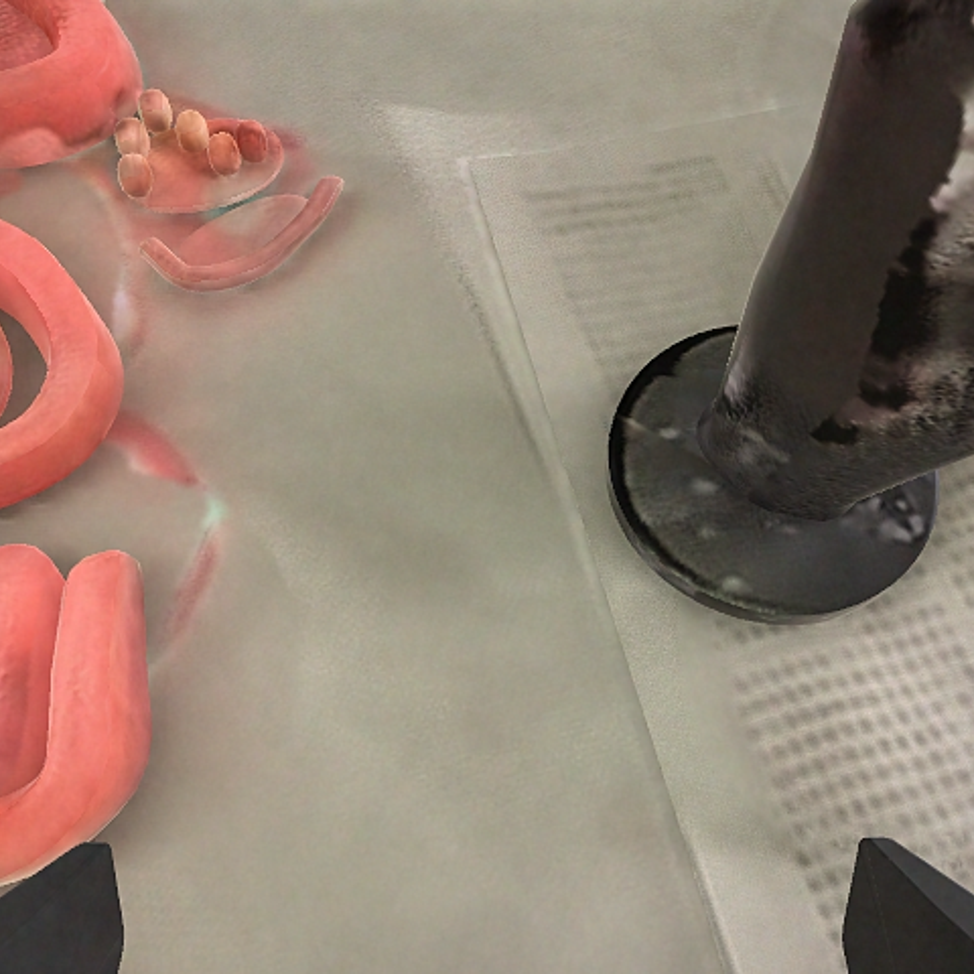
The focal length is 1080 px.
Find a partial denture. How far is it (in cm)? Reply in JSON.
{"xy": [230, 147], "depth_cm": 23.3}
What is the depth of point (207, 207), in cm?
23.6
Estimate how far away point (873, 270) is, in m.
0.140
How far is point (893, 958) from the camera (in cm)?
9.8
